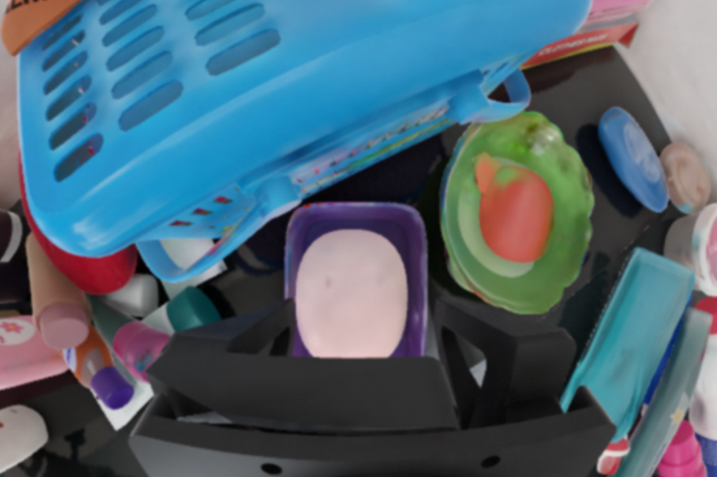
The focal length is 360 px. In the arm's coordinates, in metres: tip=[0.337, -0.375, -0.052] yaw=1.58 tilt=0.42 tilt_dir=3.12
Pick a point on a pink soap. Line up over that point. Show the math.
Pink soap: pixel (342, 296)
Going straight down, the gripper lands at: (362, 303)
Offset right in the picture ≈ -0.011 m
Offset up in the picture ≈ 0.004 m
Picture right, in the arm's axes = (cos(yaw), sin(yaw)) = (cos(1.58), sin(1.58)) = (-0.009, 1.000)
Picture up, in the arm's axes = (-sin(yaw), cos(yaw)) = (-1.000, -0.009)
Move = offset right × picture right + offset up × picture up = -0.011 × (-0.009, 1.000) + 0.004 × (-1.000, -0.009) = (-0.004, -0.011) m
New position = tip + move = (0.337, -0.375) + (-0.004, -0.011) = (0.333, -0.386) m
Length of the move = √((-0.004)² + (-0.011)²) = 0.012 m
Lined up before moving (within 0.02 m)? 0.012 < 0.02, so yes
